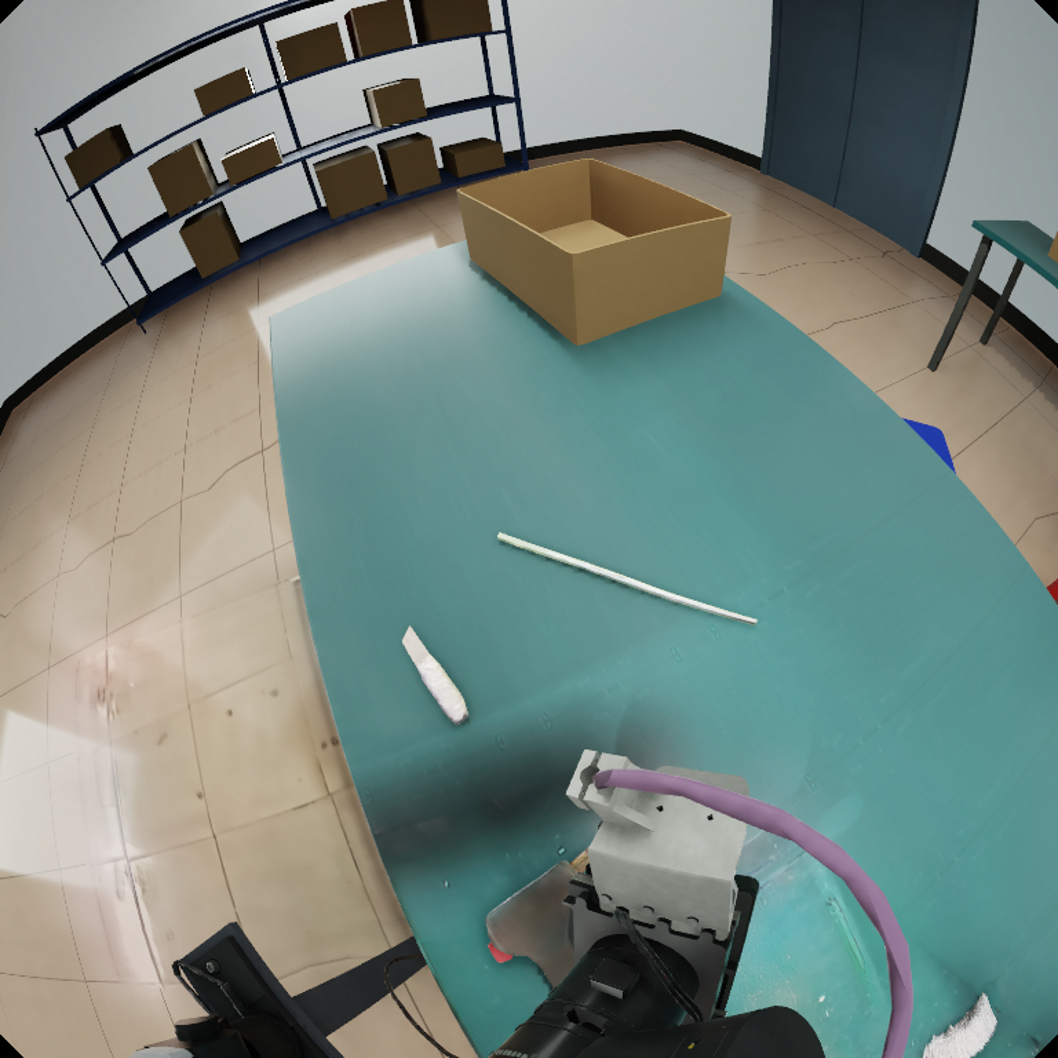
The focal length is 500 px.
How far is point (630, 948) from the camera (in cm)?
16.0
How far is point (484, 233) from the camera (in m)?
0.77
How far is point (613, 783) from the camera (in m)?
0.15
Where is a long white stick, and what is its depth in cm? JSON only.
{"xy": [504, 536], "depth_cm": 51.8}
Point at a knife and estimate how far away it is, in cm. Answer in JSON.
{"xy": [426, 663], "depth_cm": 45.1}
